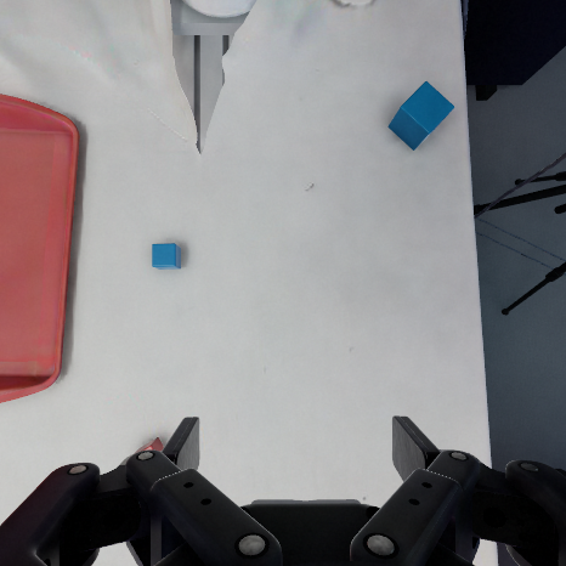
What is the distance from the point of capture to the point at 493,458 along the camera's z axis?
1.200m

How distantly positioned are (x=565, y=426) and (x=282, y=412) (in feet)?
4.181

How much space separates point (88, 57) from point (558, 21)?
120.6 centimetres

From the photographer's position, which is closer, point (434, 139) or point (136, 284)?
point (136, 284)

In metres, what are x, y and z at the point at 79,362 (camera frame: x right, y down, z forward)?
(-0.260, 0.101, 0.448)

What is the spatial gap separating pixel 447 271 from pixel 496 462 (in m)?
1.073

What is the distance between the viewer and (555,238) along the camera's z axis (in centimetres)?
127.2

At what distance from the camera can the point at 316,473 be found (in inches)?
17.68

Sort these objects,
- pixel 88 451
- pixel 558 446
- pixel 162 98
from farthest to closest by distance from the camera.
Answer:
pixel 558 446 > pixel 162 98 > pixel 88 451

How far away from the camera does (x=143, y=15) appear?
0.484 m

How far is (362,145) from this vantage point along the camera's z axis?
487 mm

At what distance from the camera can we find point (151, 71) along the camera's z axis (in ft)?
1.585

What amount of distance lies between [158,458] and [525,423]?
1464 mm

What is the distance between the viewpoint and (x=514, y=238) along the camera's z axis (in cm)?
126.6

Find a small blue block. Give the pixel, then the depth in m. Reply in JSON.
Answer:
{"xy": [169, 253], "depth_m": 0.435}

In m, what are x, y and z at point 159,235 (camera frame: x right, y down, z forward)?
(-0.164, -0.064, 0.466)

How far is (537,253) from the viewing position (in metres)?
1.265

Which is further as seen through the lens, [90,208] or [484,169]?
[484,169]
